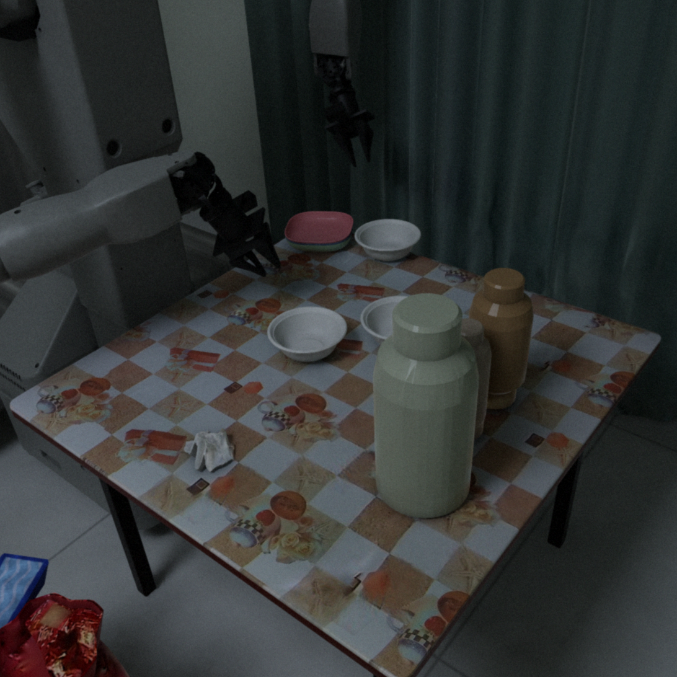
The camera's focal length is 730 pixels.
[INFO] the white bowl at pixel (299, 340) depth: 1.3 metres.
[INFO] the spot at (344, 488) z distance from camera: 1.0 metres.
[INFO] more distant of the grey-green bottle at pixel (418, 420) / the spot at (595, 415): The spot at (595, 415).
